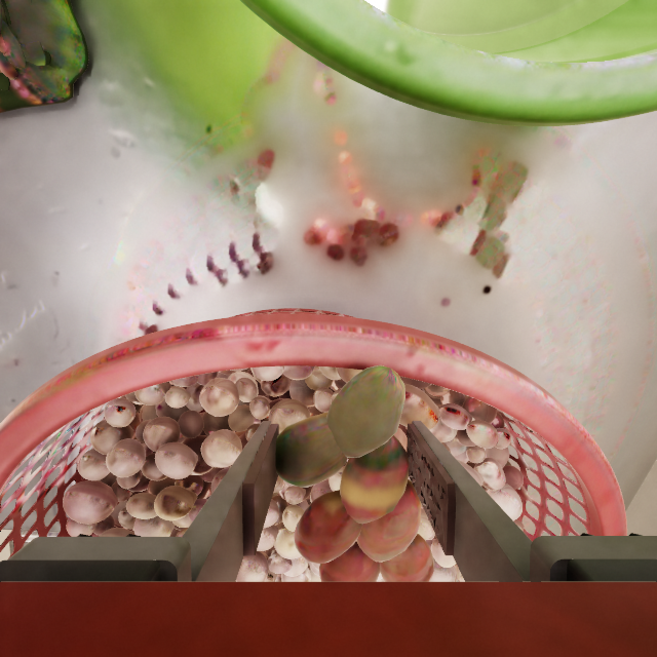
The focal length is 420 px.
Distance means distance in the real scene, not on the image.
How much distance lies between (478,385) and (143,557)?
148 millimetres

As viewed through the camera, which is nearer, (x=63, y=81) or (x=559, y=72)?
(x=559, y=72)

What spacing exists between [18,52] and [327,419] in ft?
0.839

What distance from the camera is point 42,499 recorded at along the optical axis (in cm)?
25.6

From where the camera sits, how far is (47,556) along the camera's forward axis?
0.061 meters

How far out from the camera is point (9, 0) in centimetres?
21.5

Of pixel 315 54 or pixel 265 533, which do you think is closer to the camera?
pixel 315 54

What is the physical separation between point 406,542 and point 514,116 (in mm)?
170

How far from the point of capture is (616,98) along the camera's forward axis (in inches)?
6.19

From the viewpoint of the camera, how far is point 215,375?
251 mm

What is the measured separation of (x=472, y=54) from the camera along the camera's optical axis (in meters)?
0.148

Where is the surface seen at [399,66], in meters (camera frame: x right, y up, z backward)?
(0.025, 0.093, -0.147)

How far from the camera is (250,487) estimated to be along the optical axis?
0.348ft

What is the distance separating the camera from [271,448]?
13.8 centimetres

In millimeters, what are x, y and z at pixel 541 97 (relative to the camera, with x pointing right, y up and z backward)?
(79, 86, -154)

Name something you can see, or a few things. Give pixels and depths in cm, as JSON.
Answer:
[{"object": "shallot", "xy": [176, 460], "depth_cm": 23.1}, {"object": "red plastic basket", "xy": [174, 354], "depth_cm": 16.2}]

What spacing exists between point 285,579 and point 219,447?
138mm

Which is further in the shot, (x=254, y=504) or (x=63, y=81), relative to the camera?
(x=63, y=81)
